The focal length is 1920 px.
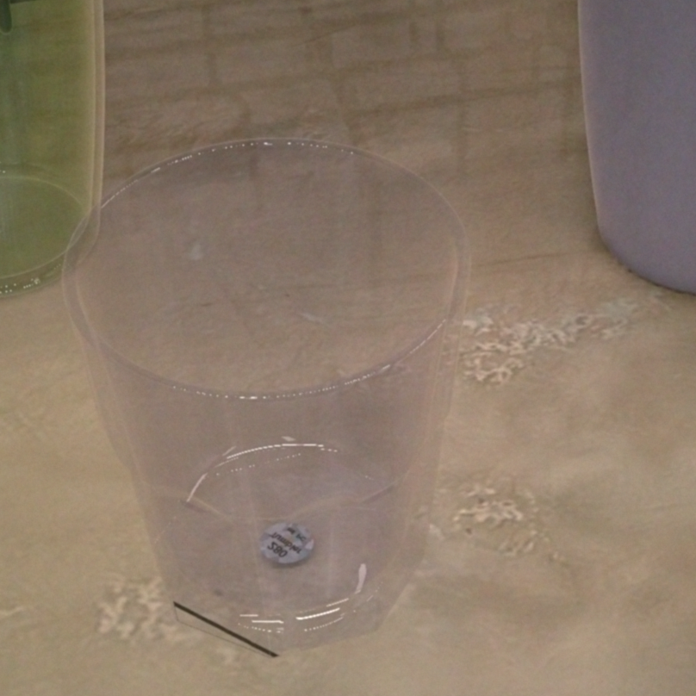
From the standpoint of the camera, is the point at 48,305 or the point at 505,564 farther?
the point at 48,305

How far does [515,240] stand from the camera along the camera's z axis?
53.4cm

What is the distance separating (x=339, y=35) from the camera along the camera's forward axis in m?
0.61

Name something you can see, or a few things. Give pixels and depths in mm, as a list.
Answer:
- clear cup (287, 290): 440 mm

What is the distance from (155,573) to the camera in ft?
1.46

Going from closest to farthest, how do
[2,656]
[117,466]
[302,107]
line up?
[2,656] < [117,466] < [302,107]

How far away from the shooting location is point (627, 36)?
0.46 meters

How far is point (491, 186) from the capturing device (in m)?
0.55

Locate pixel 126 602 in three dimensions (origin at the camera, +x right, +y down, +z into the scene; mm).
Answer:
(-51, 58, 439)

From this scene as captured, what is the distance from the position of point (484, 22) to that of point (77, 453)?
0.732 feet

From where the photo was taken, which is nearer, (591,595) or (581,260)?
(591,595)

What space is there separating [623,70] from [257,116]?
0.14m

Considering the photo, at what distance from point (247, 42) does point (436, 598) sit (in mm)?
239

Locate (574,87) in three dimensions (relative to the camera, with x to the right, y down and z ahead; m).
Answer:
(0.069, -0.080, 0.590)

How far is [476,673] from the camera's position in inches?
16.61

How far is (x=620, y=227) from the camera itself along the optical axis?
513mm

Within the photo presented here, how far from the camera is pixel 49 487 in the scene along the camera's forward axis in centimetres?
46.7

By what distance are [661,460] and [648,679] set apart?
0.07m
